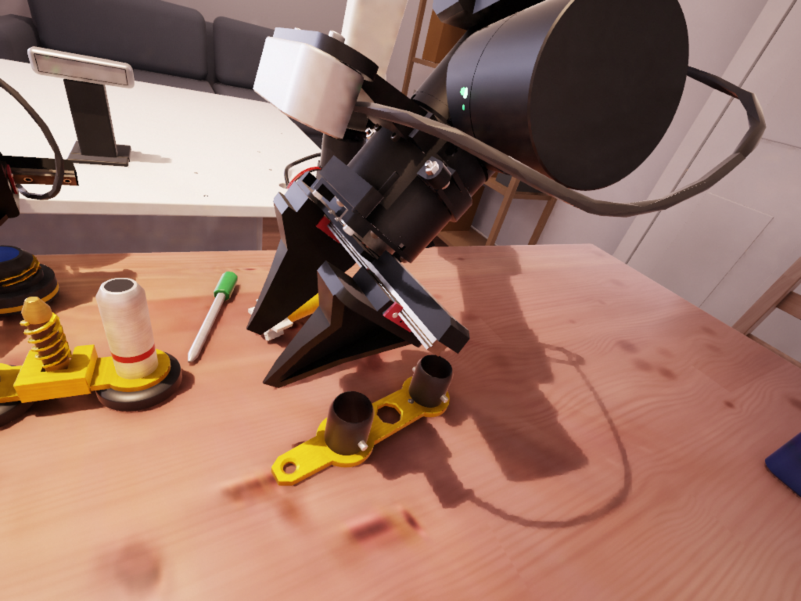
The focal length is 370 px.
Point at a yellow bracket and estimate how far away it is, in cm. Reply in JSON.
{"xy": [355, 427], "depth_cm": 21.5}
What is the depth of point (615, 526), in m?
0.236
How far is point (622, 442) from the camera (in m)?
0.298
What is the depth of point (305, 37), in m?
0.122
